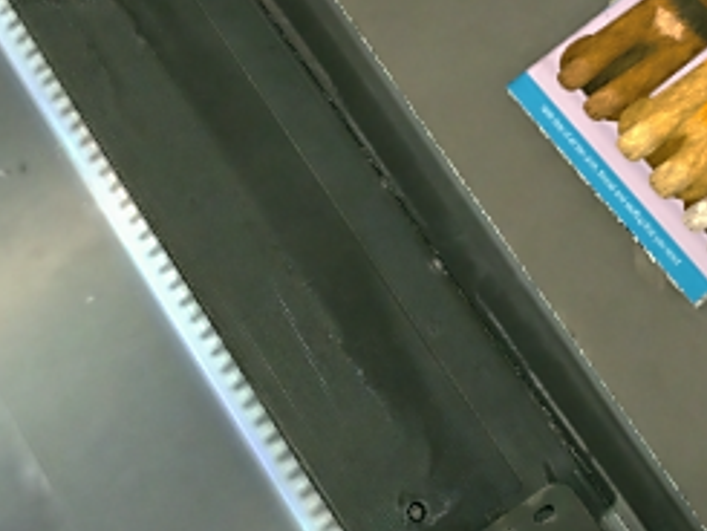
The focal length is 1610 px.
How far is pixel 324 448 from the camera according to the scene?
789 mm

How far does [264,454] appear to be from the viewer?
79.9 centimetres

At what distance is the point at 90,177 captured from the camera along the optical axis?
869 millimetres

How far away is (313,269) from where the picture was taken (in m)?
0.822

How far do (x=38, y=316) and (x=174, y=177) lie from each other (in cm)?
10.0

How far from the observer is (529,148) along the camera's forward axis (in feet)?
2.679

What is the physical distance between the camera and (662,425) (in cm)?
75.7

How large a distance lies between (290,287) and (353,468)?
10.1 cm

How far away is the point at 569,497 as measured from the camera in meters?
0.737

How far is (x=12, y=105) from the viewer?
2.934ft

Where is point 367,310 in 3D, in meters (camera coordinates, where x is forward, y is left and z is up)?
(0.809, -0.007, -0.022)

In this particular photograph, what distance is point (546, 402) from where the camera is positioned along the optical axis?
787 mm

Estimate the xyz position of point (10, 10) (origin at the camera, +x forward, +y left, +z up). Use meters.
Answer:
(0.914, 0.189, 0.141)

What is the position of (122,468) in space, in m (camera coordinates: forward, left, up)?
(0.814, 0.115, -0.102)

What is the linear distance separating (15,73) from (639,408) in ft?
1.277
